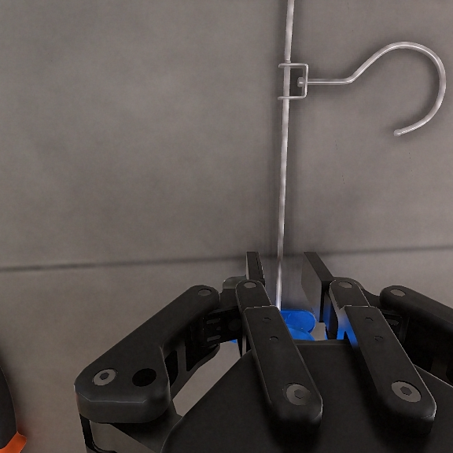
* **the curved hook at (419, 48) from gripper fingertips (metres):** 0.13
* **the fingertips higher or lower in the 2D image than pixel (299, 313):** higher
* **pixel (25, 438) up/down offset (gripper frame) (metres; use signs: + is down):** 0.15
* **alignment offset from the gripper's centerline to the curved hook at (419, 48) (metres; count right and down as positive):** [0.06, -0.11]
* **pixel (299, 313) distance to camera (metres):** 0.19
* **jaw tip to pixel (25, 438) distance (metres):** 0.23
